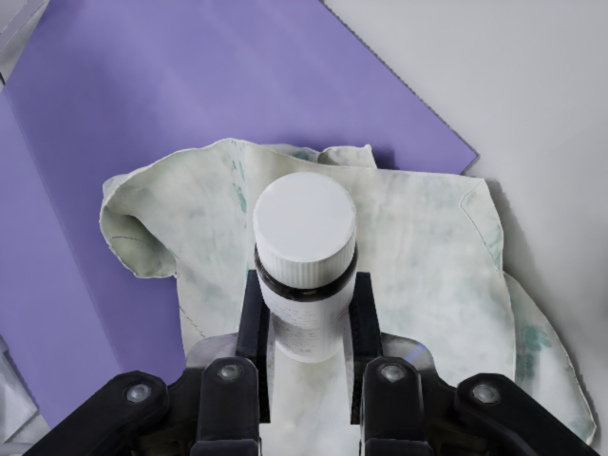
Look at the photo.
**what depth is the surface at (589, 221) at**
Roughly 24.9 cm.

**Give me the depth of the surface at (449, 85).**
Roughly 26.9 cm.

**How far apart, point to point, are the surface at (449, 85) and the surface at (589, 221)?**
Roughly 8.4 cm.

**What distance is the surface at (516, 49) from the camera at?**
Roughly 25.5 cm.

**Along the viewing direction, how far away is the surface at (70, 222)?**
Roughly 37.9 cm.

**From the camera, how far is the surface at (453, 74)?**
Roughly 26.8 cm.

